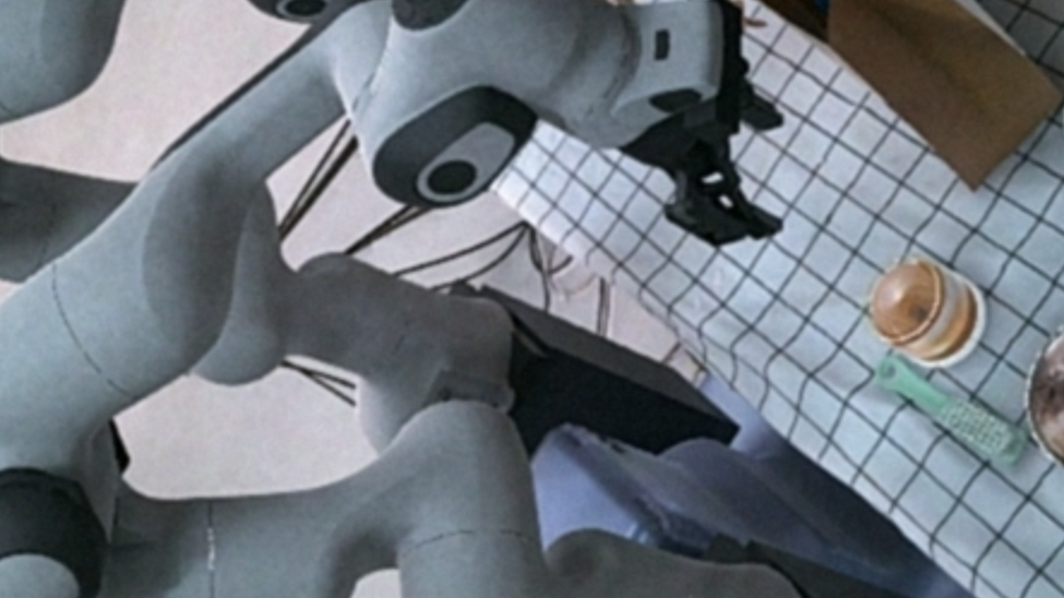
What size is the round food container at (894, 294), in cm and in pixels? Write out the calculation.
Actual size ≈ 9.4 cm
Edges: (869, 279), (970, 337)
Size in pixels = sqrt((970 - 869)^2 + (337 - 279)^2) = 116 px
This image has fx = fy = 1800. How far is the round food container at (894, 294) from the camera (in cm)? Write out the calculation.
Depth = focal length * actual size / size in pixels = 1800 * 9.4 / 116 = 145.9 cm
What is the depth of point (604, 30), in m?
1.121
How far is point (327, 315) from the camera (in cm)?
175.1
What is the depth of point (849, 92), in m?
1.720
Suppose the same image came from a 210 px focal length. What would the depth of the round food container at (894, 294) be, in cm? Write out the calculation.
Depth = focal length * actual size / size in pixels = 210 * 9.4 / 116 = 17.0 cm
